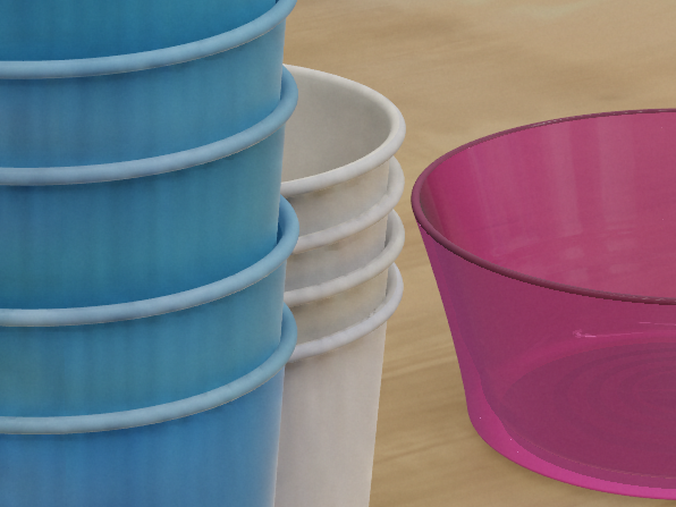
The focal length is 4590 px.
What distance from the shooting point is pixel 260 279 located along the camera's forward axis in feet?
2.211

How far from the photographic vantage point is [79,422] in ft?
2.176

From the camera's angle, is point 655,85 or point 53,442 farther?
point 655,85

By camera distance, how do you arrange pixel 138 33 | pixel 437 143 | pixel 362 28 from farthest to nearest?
pixel 362 28 → pixel 437 143 → pixel 138 33

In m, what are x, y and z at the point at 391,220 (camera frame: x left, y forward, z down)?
(-0.009, 0.794, -0.006)

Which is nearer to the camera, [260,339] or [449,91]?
[260,339]

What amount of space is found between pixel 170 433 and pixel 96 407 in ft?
0.042

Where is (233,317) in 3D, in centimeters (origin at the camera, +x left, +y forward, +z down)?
(1.5, 67.3, 0.9)

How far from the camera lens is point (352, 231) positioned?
0.764 meters

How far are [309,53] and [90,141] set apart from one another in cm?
56.0

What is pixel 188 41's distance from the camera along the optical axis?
2.146 feet

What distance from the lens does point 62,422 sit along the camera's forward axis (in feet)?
2.175

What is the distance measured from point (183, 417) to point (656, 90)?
52.4cm

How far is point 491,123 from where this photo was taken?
3.793 ft

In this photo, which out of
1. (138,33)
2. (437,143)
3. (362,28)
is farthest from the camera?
(362,28)

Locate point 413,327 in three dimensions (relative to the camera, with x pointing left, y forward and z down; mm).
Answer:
(-17, 1023, 16)

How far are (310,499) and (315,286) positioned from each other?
4.1 centimetres

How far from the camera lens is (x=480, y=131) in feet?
3.774

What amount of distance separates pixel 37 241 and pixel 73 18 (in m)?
0.033

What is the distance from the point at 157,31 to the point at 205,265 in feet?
0.125

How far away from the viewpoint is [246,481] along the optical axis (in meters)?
0.687

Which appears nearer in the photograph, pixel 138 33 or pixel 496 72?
pixel 138 33

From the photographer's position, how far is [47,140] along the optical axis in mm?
650
